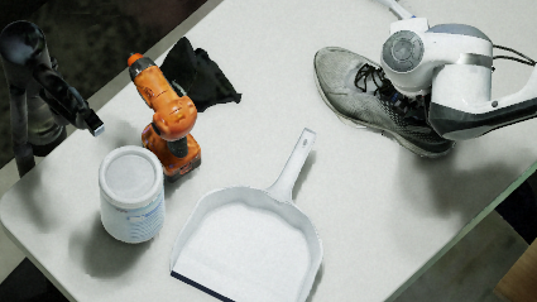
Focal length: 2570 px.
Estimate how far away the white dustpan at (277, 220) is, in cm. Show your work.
True size ≈ 20.9 cm
Endpoints: (214, 189), (321, 242)
Size in the image = √((321 - 214)² + (242 - 189)²) = 119 px
Distance from the camera = focal length × true size / size in the image = 2570 × 20.9 / 119 = 451.4 cm
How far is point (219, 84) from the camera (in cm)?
459.5
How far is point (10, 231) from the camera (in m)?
4.528
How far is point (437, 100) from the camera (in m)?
4.154
